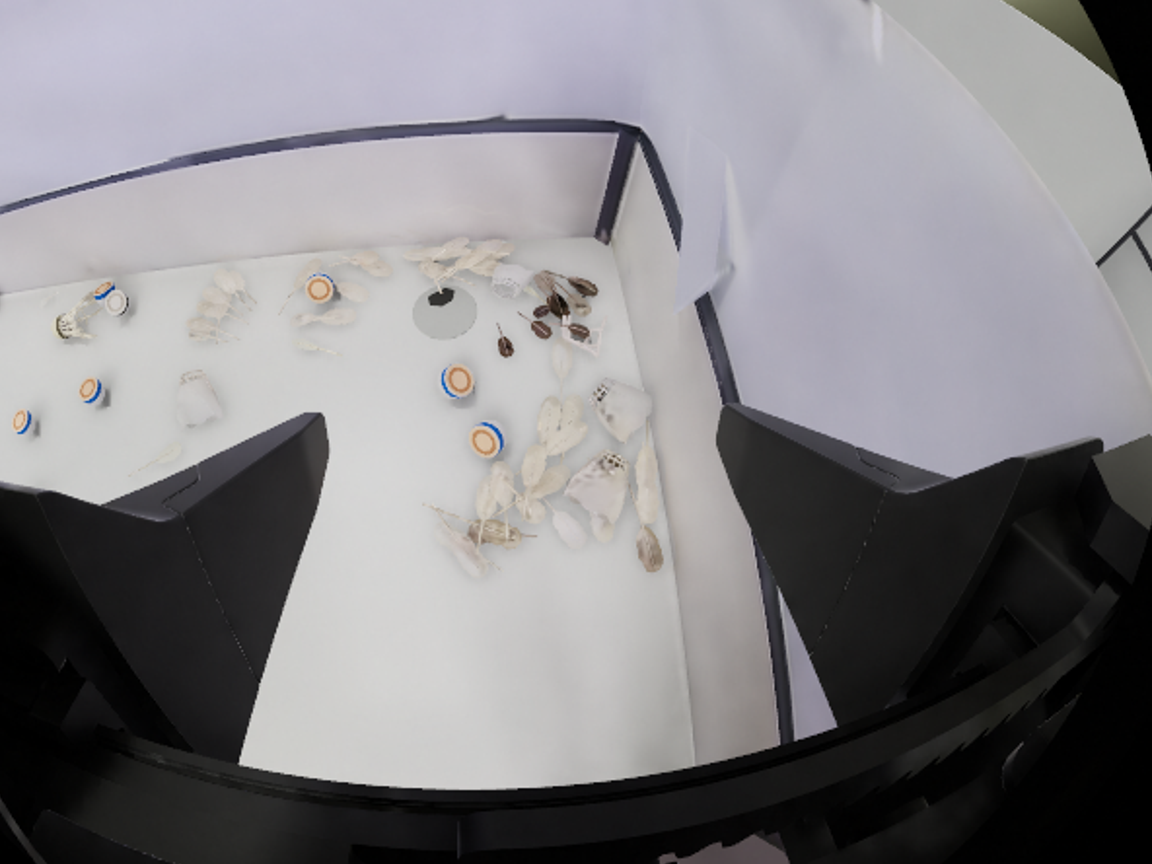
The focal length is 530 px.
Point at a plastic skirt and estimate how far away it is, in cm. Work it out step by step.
Position in the image: (610, 479)
Edge pixels: (588, 509), (616, 453)
Size in pixels = sqrt((616 - 588)^2 + (509 - 453)^2) = 63 px
Physical size ≈ 4.7 cm
Distance = focal length * physical size / size in pixels = 530 * 4.7 / 63 = 39.5 cm
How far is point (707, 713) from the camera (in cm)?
28.0
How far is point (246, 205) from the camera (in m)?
0.428
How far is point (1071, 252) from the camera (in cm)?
6.7
